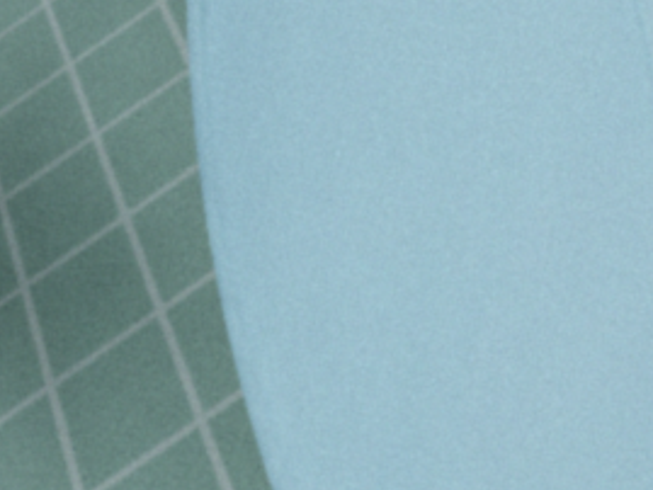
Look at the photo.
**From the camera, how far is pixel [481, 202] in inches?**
6.3 inches

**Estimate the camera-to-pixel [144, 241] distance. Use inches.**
17.9 inches

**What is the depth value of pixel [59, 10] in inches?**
22.3 inches

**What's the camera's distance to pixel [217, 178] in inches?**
9.6 inches

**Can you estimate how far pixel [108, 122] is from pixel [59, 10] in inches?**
3.2 inches

